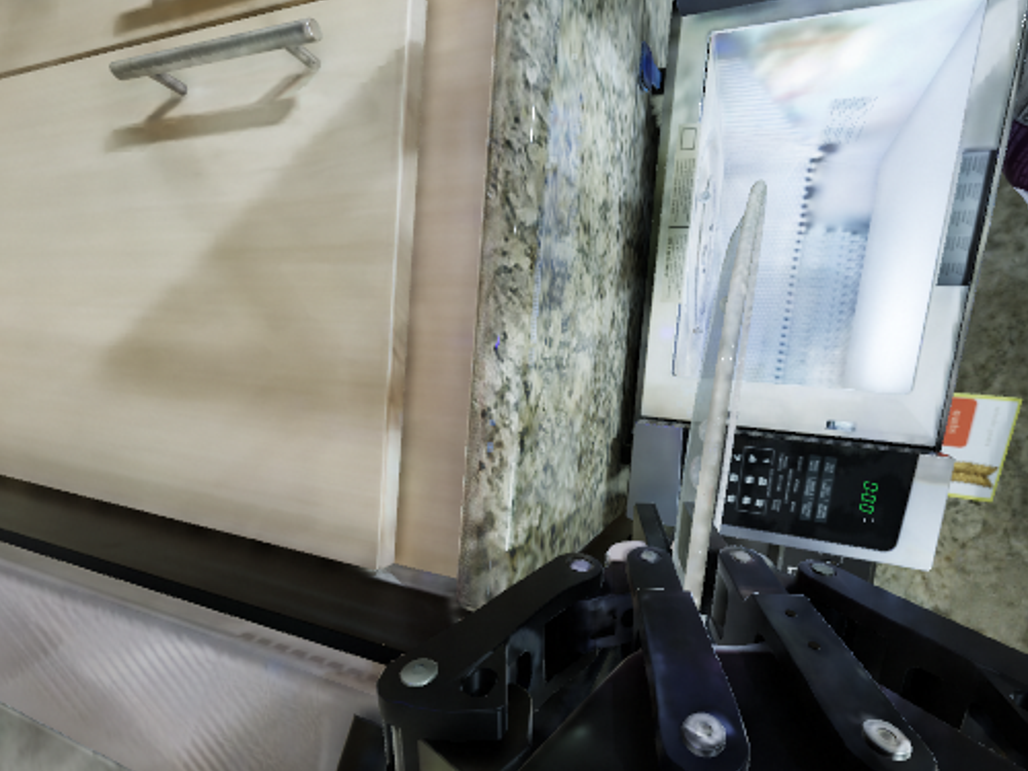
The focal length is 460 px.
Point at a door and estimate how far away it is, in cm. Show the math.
Pixel: (241, 282)
Endpoints: (147, 511), (175, 37)
Size in pixels = sqrt((175 - 147)^2 + (511 - 37)^2) = 475 px
True size ≈ 37.7 cm
Depth = focal length * true size / size in pixels = 460 * 37.7 / 475 = 36.5 cm
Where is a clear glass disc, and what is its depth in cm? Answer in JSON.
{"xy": [704, 482], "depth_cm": 12.3}
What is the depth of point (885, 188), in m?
0.574
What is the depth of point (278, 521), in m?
0.363
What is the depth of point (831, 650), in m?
0.082
